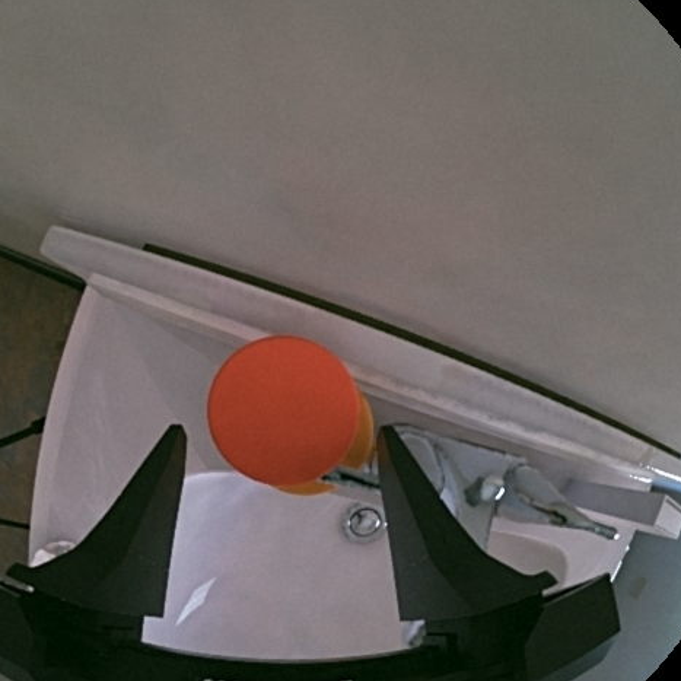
1. The tap lever at column 534, row 495 is how far from the camera? Report lengths in centimeters. Tell me briefly.
Around 18.1cm.
2. Is it pixel column 484, row 368 or pixel column 22, row 347 that's farther from the camera? Tell me briefly.
My answer is pixel column 22, row 347.
3. The white box at column 595, row 503 is it farther from camera than pixel column 32, row 376?
No
